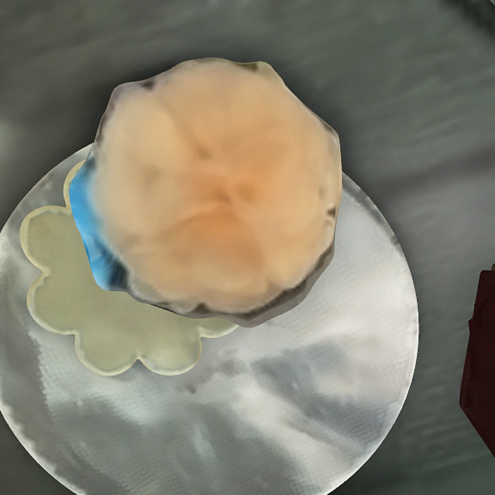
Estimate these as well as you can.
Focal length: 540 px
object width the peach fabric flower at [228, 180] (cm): 5.0
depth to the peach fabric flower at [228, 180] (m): 0.099
